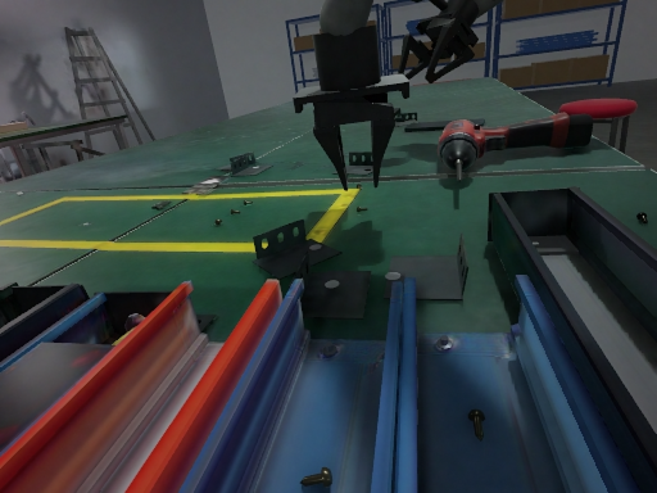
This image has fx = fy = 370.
how far is the black rail seen at (x=30, y=316) from the red stool seen at (x=617, y=105) in real life
214.8 cm

Say the depth of the red cordless drill seen at (x=458, y=145).
46.8 cm

How far back from the lens is the black rail seen at (x=30, y=316)?
20.3 cm

Does the red stool seen at (x=617, y=105) or the spot at (x=191, y=328) sit farther from the camera?
the red stool seen at (x=617, y=105)

